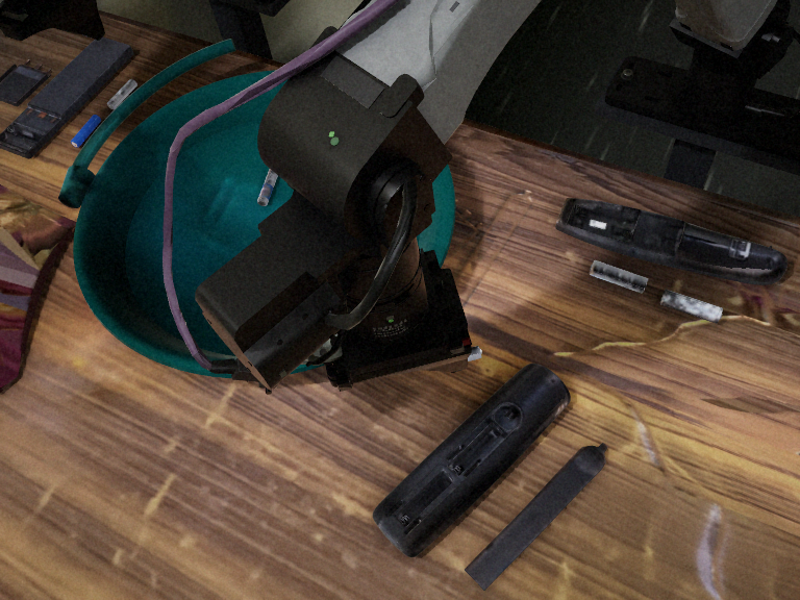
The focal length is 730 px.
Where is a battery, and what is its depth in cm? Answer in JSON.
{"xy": [680, 299], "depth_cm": 61.9}
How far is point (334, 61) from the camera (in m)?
0.34
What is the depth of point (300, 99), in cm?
34.5
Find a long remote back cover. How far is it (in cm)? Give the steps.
Location: (505, 541)
Opposite edges: (474, 580), (605, 444)
Apparent size = sqrt((605 - 474)^2 + (580 - 444)^2) = 189 px
Real size: about 14.5 cm
Distance from the camera = focal length * real size / apparent size = 730 * 14.5 / 189 = 56.0 cm
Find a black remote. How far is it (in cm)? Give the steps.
Location: (481, 442)
Opposite edges: (388, 539), (558, 376)
Apparent size = sqrt((558 - 388)^2 + (539 - 376)^2) = 236 px
Real size: about 18.3 cm
Distance from the camera = focal length * real size / apparent size = 730 * 18.3 / 236 = 56.6 cm
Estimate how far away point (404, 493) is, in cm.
54.2
